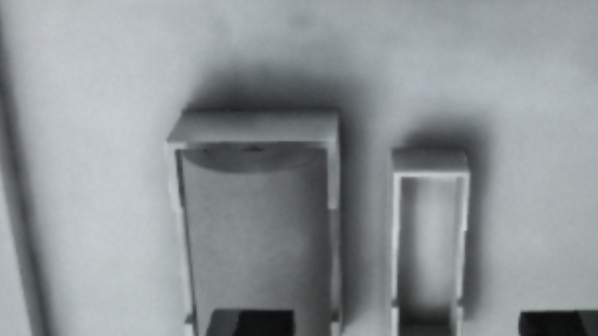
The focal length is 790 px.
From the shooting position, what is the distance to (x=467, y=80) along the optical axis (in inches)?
7.49

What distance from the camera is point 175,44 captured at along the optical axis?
19.2 centimetres

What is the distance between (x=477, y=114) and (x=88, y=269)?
112 mm

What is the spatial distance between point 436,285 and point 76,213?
97 millimetres

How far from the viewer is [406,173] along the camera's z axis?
0.19m

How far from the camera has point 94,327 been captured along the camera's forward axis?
226 mm

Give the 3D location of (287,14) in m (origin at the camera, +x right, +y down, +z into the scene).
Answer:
(-0.003, -0.036, 0.187)

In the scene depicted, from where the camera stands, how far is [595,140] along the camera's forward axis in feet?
0.64

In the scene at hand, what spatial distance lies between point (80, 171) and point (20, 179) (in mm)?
16

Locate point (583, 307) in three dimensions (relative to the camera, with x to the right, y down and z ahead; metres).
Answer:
(0.079, 0.039, 0.214)

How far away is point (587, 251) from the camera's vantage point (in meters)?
0.21

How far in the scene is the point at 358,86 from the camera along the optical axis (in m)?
0.19

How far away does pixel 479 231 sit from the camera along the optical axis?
207 mm

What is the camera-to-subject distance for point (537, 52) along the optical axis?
186 mm

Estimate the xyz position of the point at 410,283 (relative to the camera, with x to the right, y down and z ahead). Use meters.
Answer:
(0.031, 0.031, 0.214)
